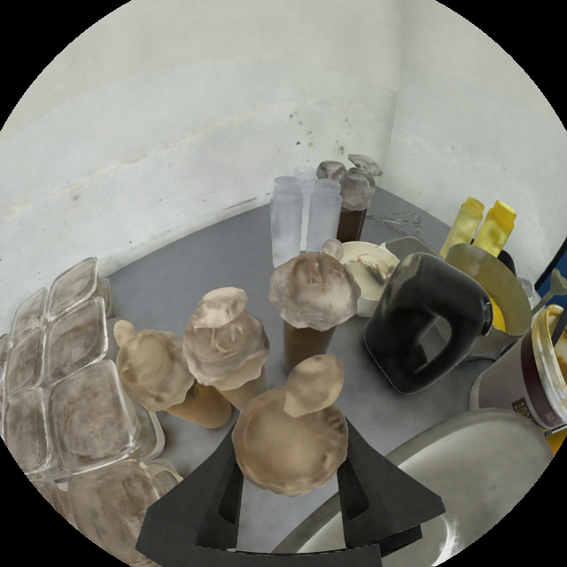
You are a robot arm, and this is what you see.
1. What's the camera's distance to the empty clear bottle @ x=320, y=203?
about 326 mm
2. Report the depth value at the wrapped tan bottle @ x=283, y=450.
about 71 mm
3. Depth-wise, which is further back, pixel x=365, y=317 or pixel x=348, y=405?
pixel x=365, y=317
